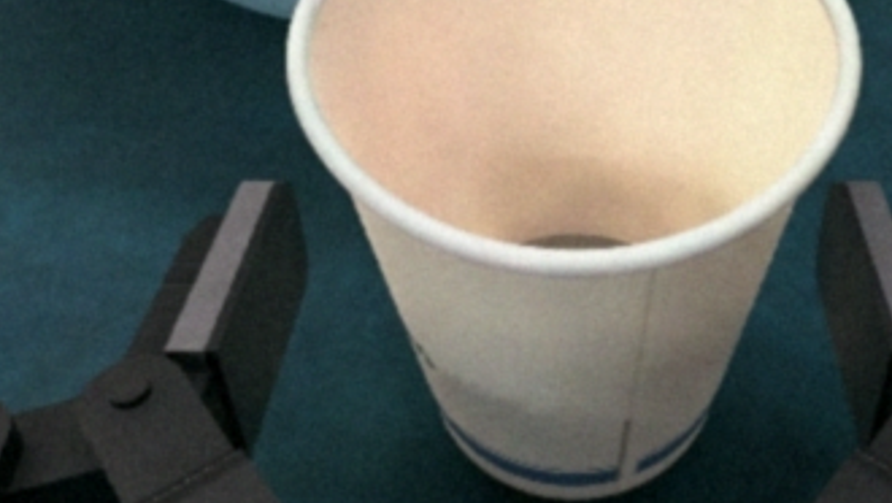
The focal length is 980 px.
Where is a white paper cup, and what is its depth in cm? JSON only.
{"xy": [633, 150], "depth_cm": 18.6}
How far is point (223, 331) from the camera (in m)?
0.127
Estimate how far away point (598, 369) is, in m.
0.128
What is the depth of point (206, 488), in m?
0.101
